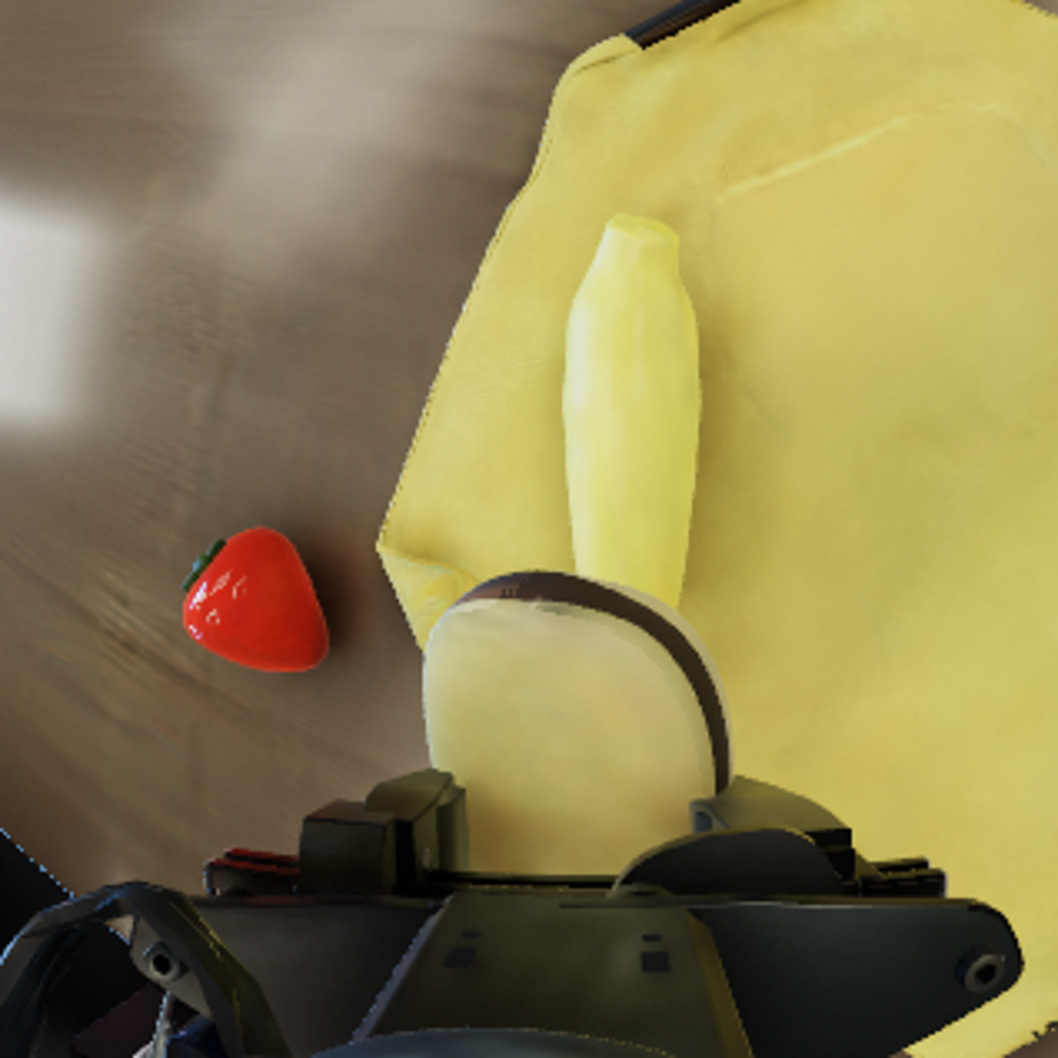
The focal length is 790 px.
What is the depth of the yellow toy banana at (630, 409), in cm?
18.0
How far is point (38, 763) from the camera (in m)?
0.274
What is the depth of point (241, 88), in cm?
23.1
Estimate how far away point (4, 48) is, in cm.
26.9
